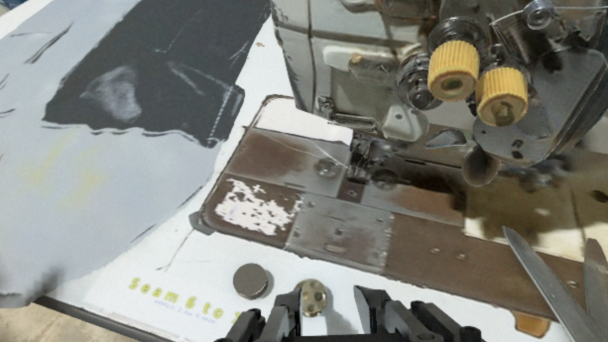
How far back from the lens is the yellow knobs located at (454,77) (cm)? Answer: 15
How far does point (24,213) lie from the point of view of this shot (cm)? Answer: 30
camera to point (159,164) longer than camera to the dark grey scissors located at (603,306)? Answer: yep
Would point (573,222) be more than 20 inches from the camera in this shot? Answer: nope
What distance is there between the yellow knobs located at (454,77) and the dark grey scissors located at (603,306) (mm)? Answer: 211
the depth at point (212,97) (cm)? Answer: 41
